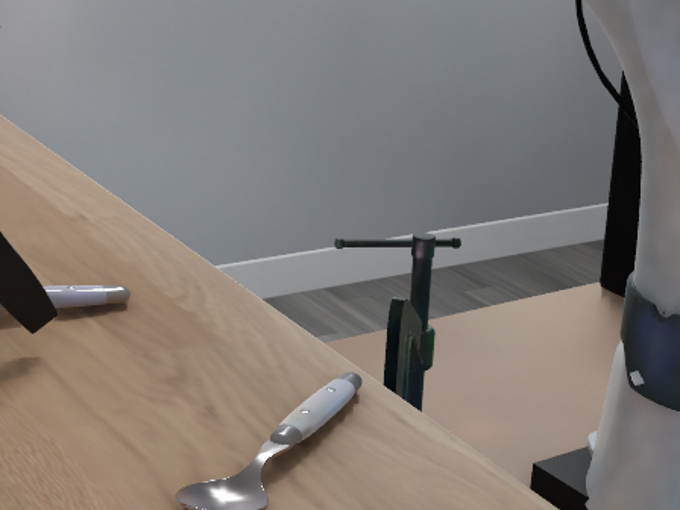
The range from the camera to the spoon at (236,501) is 64.5 centimeters.
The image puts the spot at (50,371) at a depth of 75.5 centimeters.
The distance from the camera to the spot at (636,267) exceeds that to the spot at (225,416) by 15.9 centimeters.
